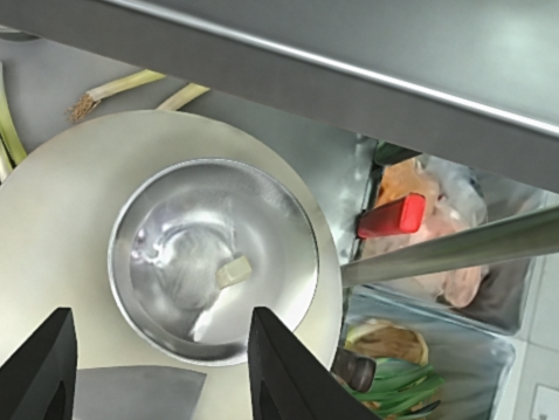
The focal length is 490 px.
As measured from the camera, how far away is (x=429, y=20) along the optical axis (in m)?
0.14

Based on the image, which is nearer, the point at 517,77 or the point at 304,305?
the point at 517,77

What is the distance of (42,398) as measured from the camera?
71 millimetres

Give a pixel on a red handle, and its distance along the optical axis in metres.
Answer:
(381,218), 0.566 metres

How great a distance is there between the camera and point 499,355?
35.63 inches

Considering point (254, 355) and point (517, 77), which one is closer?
point (254, 355)

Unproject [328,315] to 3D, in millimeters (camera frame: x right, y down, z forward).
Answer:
(42, 103, 493)

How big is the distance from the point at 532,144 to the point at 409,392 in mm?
869

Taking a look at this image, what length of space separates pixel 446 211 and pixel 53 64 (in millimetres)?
709

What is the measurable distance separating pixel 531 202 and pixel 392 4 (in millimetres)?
905

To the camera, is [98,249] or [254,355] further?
[98,249]

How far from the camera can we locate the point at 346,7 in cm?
13.8

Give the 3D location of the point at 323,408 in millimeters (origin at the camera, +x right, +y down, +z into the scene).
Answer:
(5, 27, 68)

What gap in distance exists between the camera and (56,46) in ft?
1.95

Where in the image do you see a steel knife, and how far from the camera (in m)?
[144,407], 0.423 m

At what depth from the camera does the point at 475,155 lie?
164 mm

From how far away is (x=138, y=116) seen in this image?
489 millimetres

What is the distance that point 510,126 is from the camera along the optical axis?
0.14 metres

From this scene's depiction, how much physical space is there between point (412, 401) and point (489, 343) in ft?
0.53

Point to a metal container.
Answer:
[145, 242]
